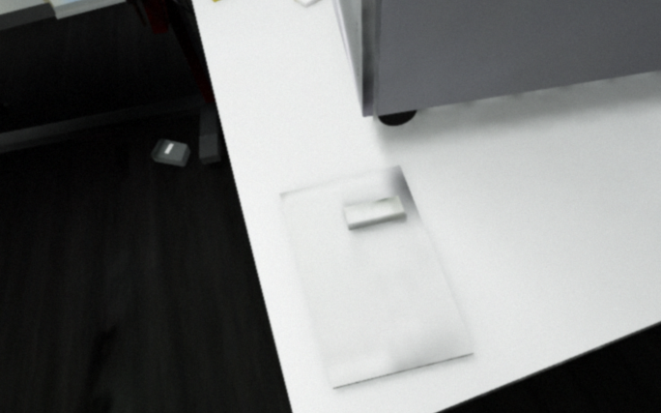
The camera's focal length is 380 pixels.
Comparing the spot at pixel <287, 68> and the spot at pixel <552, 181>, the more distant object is the spot at pixel <287, 68>.
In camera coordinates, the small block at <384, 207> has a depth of 389 millimetres.
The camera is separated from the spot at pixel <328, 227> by 400 millimetres.
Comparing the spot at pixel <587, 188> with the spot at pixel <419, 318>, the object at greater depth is the spot at pixel <587, 188>.
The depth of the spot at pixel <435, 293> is 357 millimetres.
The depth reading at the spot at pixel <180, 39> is 1264 millimetres.
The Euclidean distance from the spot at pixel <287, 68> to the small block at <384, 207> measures 292 millimetres.
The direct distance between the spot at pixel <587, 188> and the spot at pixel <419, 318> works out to 234 millimetres.
